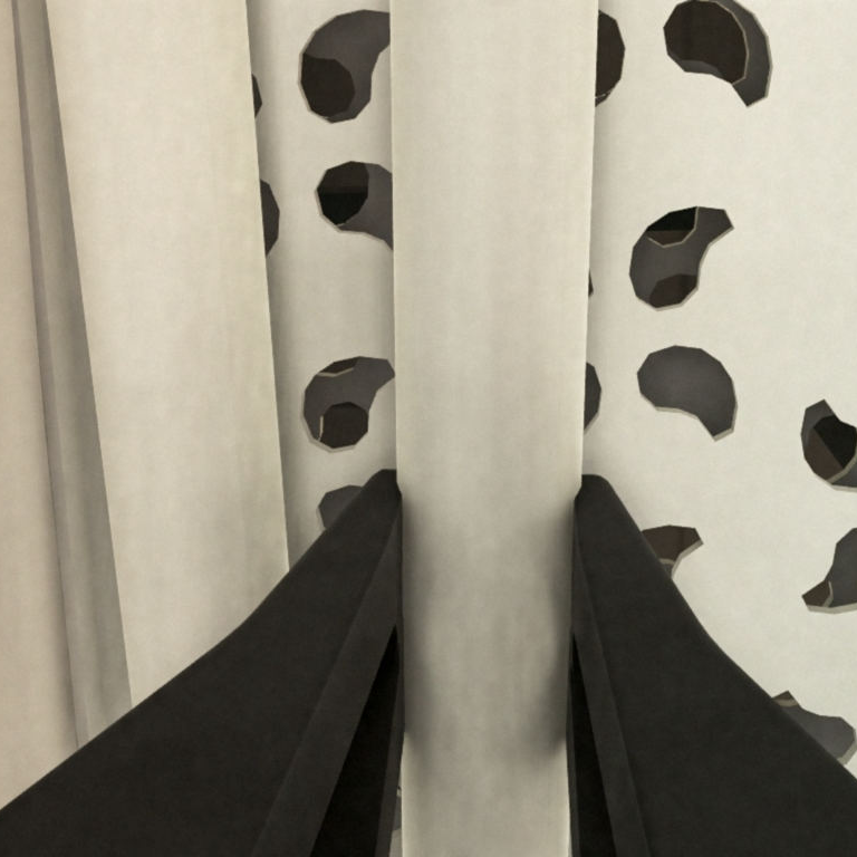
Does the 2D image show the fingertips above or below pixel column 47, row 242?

below

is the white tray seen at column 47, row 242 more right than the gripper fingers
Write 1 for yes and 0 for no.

0

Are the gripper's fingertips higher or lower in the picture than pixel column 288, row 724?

higher

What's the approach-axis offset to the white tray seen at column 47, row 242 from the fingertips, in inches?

0.6

